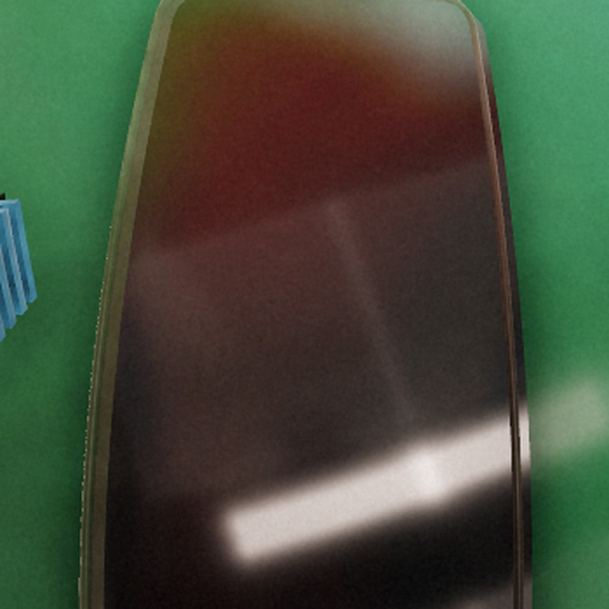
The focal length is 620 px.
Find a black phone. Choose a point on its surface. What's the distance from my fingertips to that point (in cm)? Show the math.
Where the fingertips would meet: at (326, 244), depth ≈ 8.8 cm
Black phone: at (376, 319), depth ≈ 11.3 cm
Forward = object depth − fingertip depth = 11.3 − 8.8 = 2.5 cm
Right of the fingertips ≈ 0.9 cm
Down from the fingertips ≈ 1.2 cm
Total distance = √(forward² + right² + down²) = √(2.5² + 0.9² + 1.2²) = 2.9 cm
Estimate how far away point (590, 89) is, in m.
0.141
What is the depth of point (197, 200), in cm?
11.8
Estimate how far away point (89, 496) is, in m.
0.102
